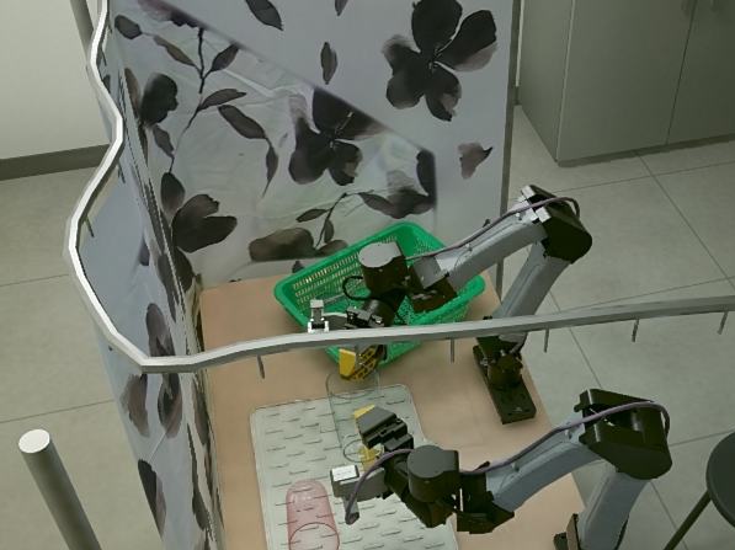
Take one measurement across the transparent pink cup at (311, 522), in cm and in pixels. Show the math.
Physical span ≈ 7.7 cm
Edge pixels: (286, 524), (334, 521)
Span in pixels = √((334 − 286)² + (524 − 521)²) = 48 px
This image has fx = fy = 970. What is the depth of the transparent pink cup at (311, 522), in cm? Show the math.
Depth = focal length × physical span ÷ span in pixels = 970 × 7.7 ÷ 48 = 155.6 cm
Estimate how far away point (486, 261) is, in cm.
160.8
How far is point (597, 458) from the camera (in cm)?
129.1
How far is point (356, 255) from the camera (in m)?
2.023
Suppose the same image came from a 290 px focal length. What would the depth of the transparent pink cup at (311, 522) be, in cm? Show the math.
Depth = focal length × physical span ÷ span in pixels = 290 × 7.7 ÷ 48 = 46.5 cm
